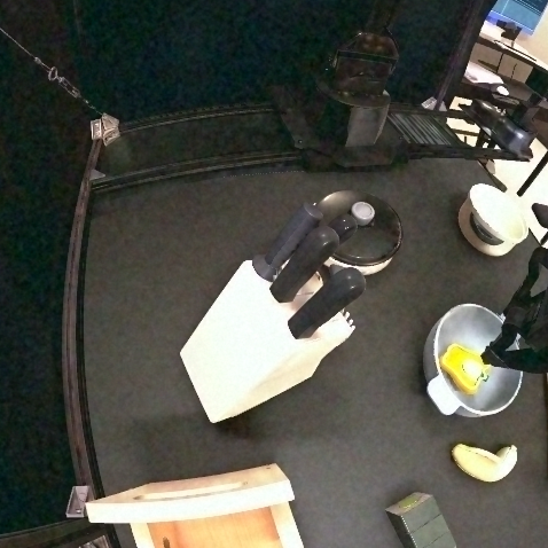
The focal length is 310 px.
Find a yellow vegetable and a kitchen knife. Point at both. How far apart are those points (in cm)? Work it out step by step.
Yellow vegetable: at (468, 362), depth: about 29.8 cm
Kitchen knife: at (307, 252), depth: about 17.3 cm
Gap across the image: about 20.9 cm
Depth gap = 29.8 - 17.3 = 12.5 cm
Straight-line distance = sqrt(gap across the image^2 + depth gap^2) = sqrt(20.9^2 + 12.5^2) = 24.4 cm
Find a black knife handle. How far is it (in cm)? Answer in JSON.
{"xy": [307, 323], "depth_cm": 17.0}
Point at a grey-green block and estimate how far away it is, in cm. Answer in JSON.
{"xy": [414, 539], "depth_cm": 18.7}
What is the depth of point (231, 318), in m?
0.210
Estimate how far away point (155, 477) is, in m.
0.219
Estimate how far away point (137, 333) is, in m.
0.292
